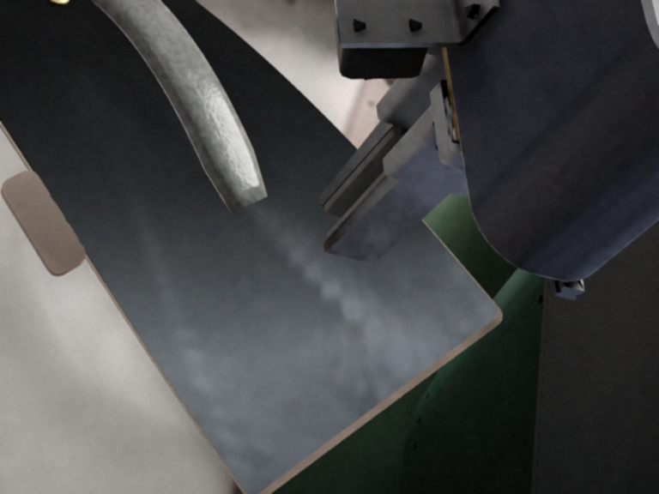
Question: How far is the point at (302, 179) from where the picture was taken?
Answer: roughly 62.9cm

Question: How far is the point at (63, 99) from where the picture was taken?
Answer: roughly 61.5cm

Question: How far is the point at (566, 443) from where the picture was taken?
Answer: roughly 105.5cm

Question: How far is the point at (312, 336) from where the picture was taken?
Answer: roughly 60.5cm

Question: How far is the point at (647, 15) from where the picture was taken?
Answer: roughly 40.6cm

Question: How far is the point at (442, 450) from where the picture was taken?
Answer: roughly 123.8cm

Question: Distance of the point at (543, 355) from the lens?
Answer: roughly 108.3cm

